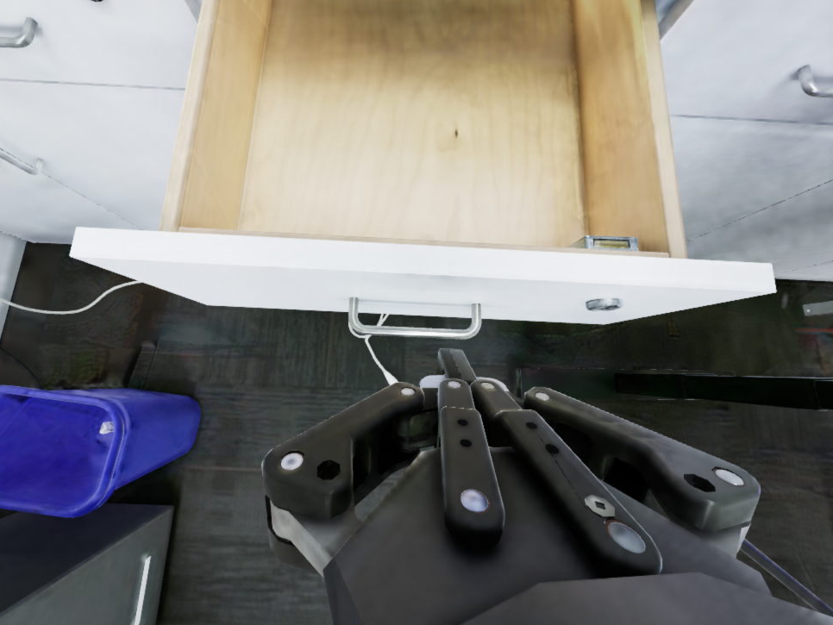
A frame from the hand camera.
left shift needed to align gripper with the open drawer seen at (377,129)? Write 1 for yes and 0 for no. 1
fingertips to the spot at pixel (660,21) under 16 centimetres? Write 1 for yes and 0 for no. 0
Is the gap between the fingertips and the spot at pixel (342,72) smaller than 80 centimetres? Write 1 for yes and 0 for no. 1
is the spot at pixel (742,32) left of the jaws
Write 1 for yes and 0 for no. 0
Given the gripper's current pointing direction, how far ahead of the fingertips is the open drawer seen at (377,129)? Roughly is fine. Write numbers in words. Twenty-one centimetres.
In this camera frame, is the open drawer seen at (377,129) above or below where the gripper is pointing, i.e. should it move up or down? Up.
